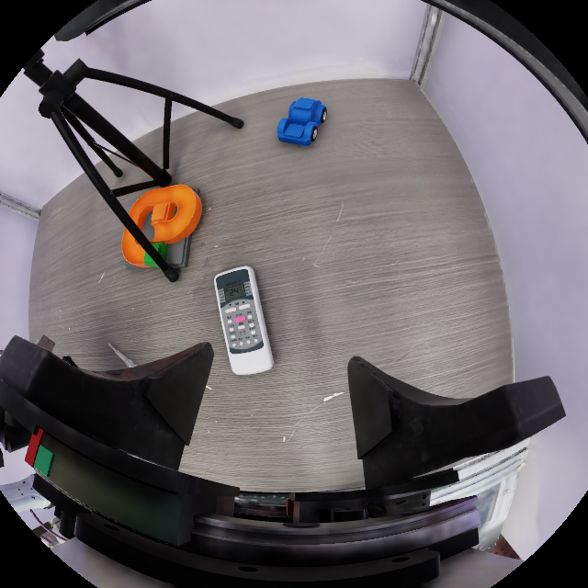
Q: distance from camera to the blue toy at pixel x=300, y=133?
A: The blue toy at pixel x=300, y=133 sits about 310 millimeters away.
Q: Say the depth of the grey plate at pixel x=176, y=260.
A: Estimated at 319 millimeters.
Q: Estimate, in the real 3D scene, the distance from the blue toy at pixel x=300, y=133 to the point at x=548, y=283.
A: approx 428 millimeters
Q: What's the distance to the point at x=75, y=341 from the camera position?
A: 355 millimeters.
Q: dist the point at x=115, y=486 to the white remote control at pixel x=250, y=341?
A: They're about 274 millimeters apart.
